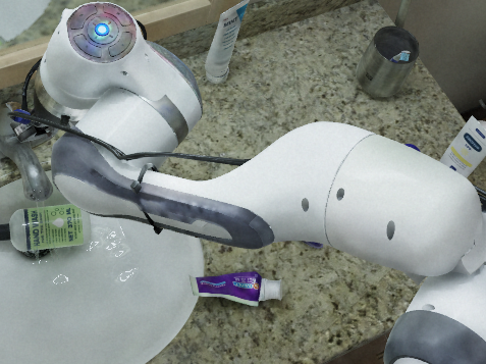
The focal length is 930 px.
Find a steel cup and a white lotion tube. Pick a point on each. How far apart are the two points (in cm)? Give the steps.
Steel cup: at (372, 61), depth ≈ 155.1 cm
White lotion tube: at (473, 148), depth ≈ 144.2 cm
Gap across the image ≈ 19.3 cm
Depth gap = 155.1 − 144.2 = 10.9 cm
Distance = √(gap across the image² + depth gap²) = √(19.3² + 10.9²) = 22.2 cm
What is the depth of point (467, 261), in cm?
77.7
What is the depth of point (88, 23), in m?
0.929
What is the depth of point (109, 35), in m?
0.926
